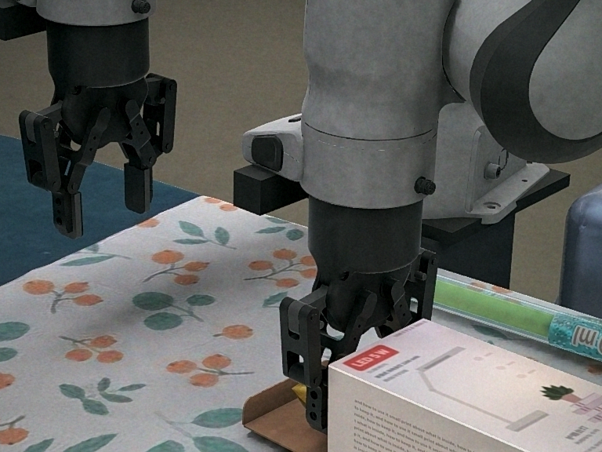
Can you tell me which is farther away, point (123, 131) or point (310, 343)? point (123, 131)
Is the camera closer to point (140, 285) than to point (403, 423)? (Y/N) N
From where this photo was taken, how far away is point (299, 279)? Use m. 1.39 m
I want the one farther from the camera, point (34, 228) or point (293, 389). point (34, 228)
